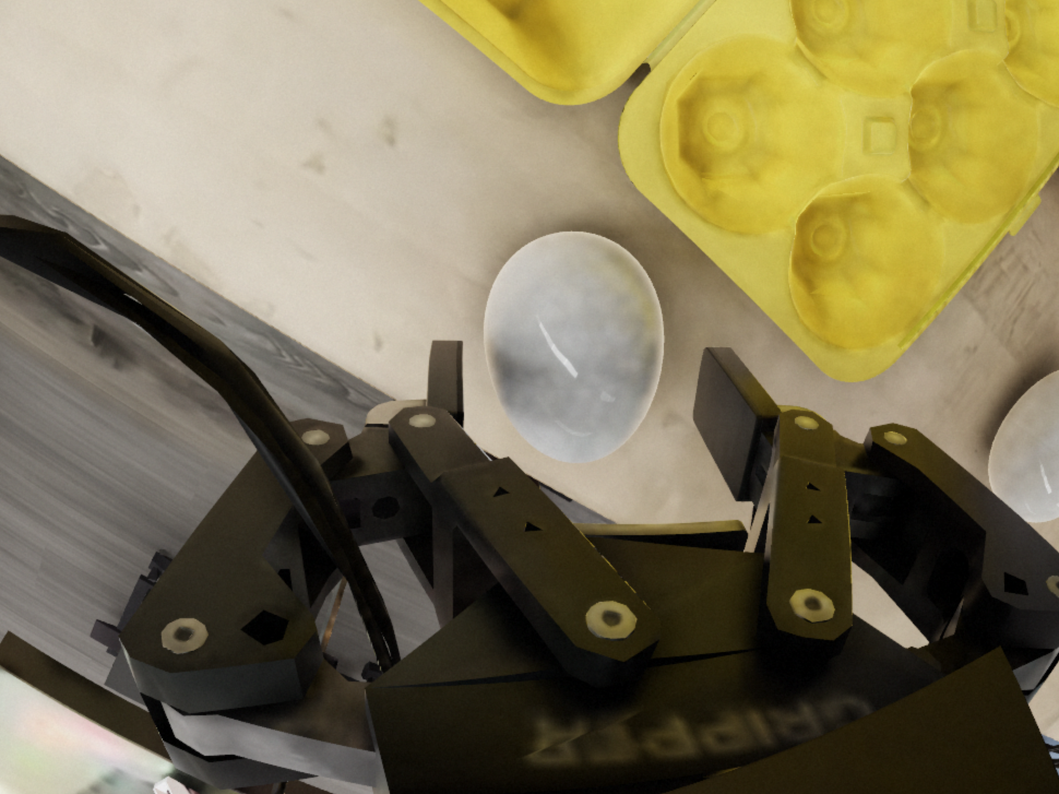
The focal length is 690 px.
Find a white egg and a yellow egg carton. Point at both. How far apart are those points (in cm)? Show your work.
White egg: pixel (606, 334), depth ≈ 14.9 cm
Yellow egg carton: pixel (919, 116), depth ≈ 16.6 cm
Gap in the image plane ≈ 12.1 cm
Depth gap = 16.6 - 14.9 = 1.7 cm
Straight-line distance = √(gap in the image plane² + depth gap²) = √(12.1² + 1.7²) = 12.2 cm
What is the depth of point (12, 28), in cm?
15.2
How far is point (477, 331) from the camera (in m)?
0.196
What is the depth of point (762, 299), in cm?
16.0
